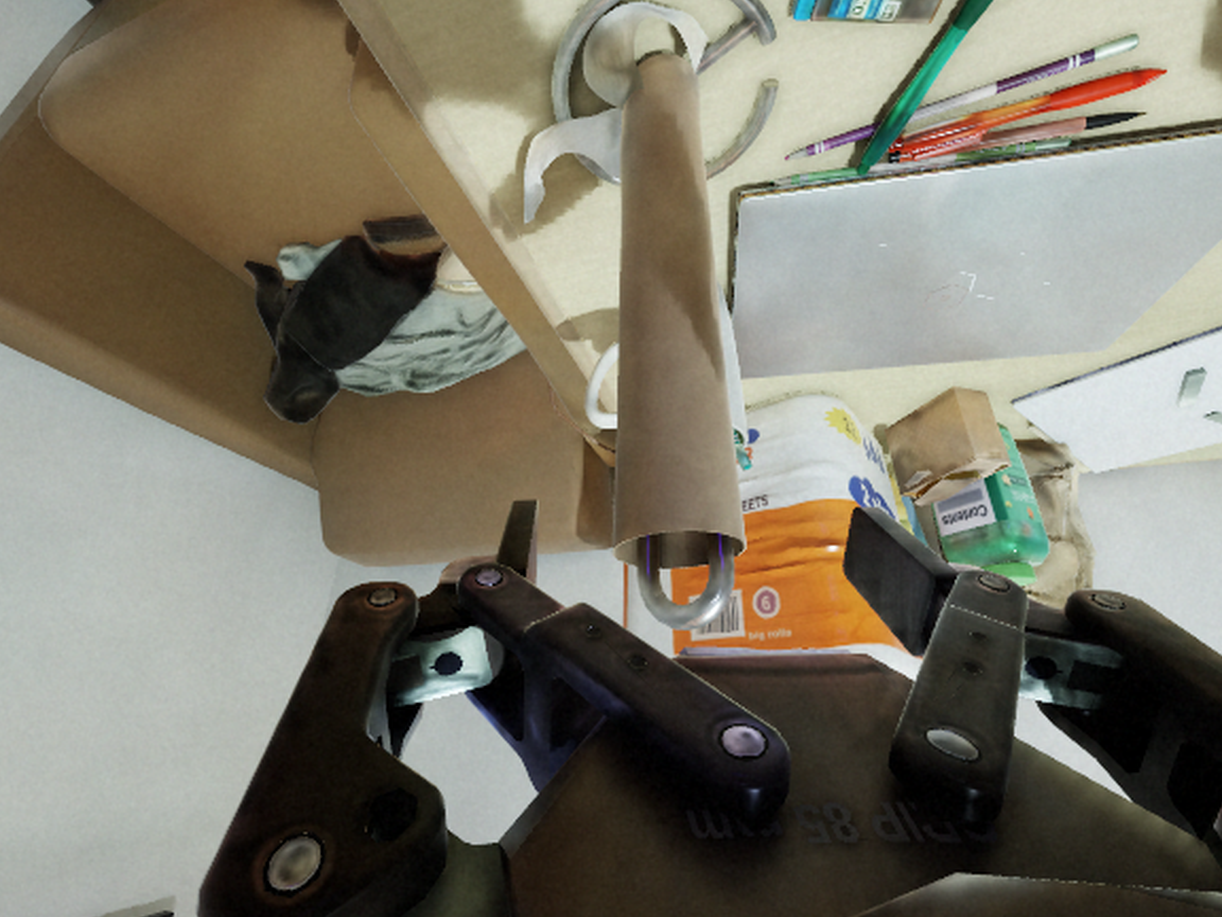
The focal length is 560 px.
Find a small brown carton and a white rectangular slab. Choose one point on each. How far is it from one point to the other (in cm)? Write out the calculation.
Small brown carton: at (934, 438), depth ≈ 63.4 cm
White rectangular slab: at (1100, 410), depth ≈ 64.2 cm
Difference across the image ≈ 19.8 cm
Depth difference = 64.2 − 63.4 = 0.8 cm
Straight-line distance = √(difference across the image² + depth difference²) = √(19.8² + 0.8²) = 19.8 cm
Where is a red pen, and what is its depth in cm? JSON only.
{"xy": [1112, 85], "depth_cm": 32.2}
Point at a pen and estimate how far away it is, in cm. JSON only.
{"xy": [1051, 130], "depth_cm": 34.9}
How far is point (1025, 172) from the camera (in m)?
0.361
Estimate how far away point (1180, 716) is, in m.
0.087
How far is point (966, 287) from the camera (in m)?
0.454
